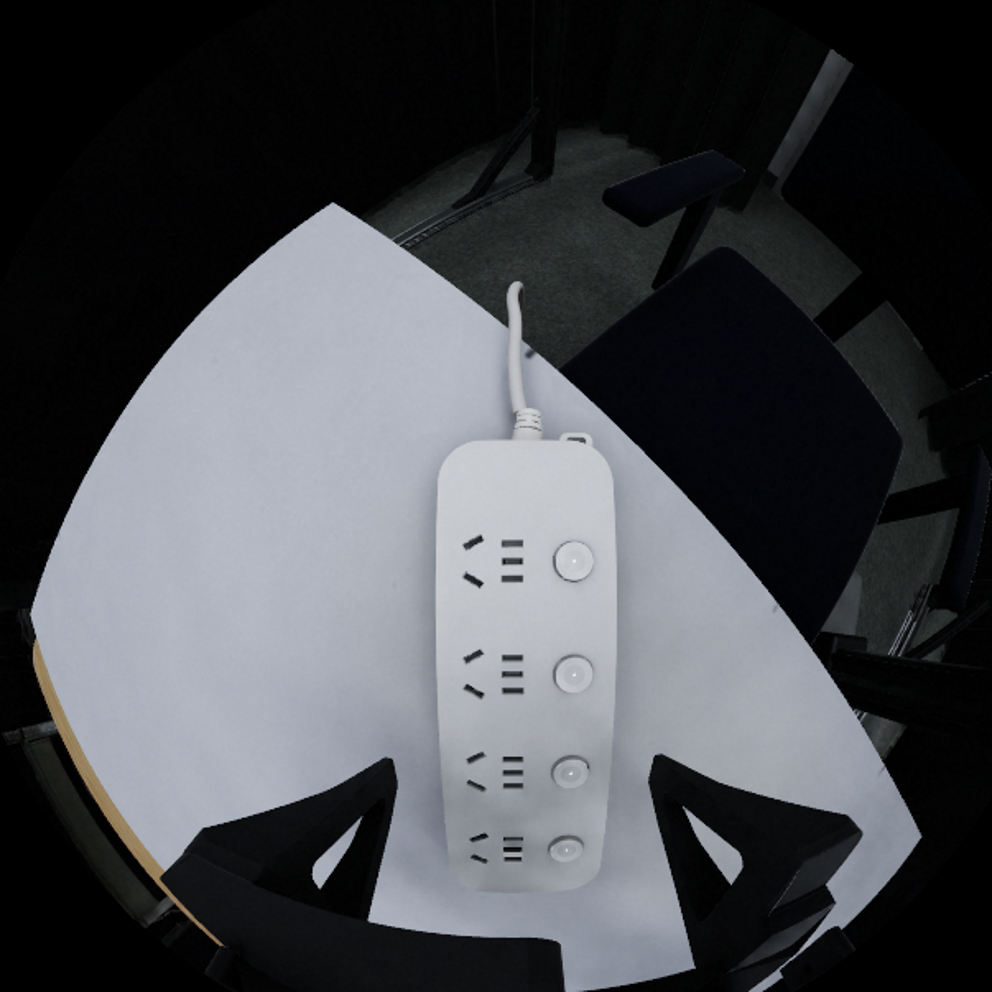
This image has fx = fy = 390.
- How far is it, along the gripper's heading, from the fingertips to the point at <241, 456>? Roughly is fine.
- 3 inches along the approach axis.
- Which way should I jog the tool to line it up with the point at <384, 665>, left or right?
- Pretty sure it's left.
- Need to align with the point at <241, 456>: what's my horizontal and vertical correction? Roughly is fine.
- You'd go 6 inches left and 4 inches up.
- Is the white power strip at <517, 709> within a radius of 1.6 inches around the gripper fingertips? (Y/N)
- Y
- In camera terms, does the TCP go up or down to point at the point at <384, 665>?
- Move up in the image.
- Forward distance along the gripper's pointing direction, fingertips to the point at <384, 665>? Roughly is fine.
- About 2 inches along the axis.
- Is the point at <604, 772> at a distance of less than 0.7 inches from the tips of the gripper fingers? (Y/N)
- N
